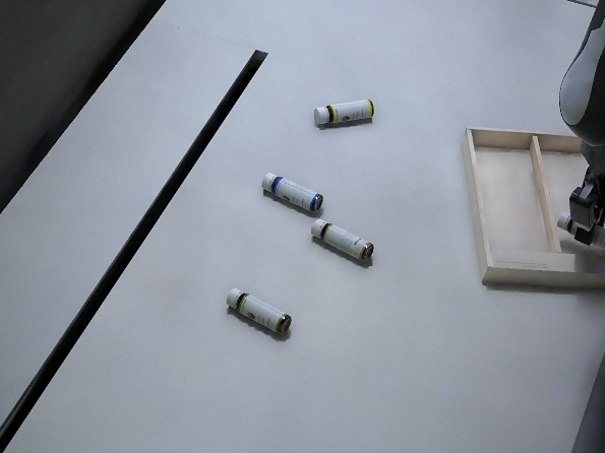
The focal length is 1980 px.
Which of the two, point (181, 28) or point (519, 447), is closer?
point (519, 447)

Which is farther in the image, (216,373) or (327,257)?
(327,257)

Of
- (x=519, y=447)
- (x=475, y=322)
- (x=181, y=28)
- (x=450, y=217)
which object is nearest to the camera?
(x=519, y=447)

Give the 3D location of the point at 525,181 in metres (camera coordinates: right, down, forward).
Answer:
(0.287, -0.058, 2.556)

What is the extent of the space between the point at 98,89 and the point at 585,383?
77.5cm

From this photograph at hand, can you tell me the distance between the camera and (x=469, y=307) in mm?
2350

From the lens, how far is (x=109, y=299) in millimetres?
2292

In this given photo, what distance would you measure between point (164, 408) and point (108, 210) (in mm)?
347

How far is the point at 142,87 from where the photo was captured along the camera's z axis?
2627 mm

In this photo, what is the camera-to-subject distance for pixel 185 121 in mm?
2579

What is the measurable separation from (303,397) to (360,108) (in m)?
0.543

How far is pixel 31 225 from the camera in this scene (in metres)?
2.378

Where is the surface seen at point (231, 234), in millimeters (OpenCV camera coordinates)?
(-87, 9, 2409)

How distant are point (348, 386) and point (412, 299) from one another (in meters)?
0.178

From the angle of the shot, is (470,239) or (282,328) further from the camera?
(470,239)

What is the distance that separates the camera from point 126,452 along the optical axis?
210.4cm

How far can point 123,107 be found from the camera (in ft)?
8.492

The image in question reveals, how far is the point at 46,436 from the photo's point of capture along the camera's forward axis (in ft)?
6.921

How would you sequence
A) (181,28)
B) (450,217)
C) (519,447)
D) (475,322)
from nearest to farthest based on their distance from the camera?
1. (519,447)
2. (475,322)
3. (450,217)
4. (181,28)

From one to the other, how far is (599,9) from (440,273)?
0.425 metres

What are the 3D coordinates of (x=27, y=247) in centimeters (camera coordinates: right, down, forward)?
(-32.5, 2.5, 234.7)

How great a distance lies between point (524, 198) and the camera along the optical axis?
2.527 meters

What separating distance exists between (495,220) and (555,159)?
0.167 m
